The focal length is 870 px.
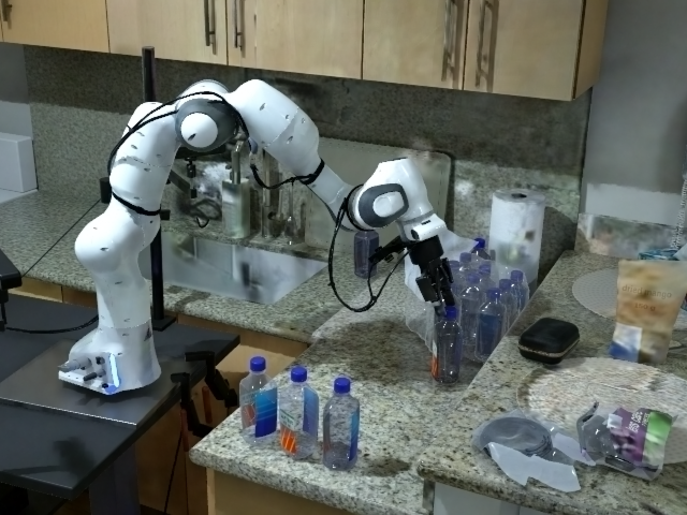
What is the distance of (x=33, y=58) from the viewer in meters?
3.106

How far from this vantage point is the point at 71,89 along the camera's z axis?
10.092 ft

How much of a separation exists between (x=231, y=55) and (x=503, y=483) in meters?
1.466

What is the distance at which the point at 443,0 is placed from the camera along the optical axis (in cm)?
209.3

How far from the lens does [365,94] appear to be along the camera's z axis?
2590mm

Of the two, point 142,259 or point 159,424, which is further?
point 142,259

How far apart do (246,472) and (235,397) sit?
49.1 cm

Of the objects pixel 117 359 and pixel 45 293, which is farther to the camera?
pixel 45 293

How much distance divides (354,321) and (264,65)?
0.736 metres

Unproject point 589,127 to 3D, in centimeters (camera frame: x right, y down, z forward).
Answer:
(67.2, -35.6, 235.0)

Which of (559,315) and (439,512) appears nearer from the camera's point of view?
(439,512)

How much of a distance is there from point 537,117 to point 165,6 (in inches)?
42.52

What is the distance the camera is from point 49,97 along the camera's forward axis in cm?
313.0

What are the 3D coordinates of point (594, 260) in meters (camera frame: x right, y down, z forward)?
(0.695, 0.007, 2.388)

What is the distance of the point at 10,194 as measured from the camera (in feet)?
10.607

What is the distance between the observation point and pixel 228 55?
240.5 cm

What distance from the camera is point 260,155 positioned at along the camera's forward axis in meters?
2.820
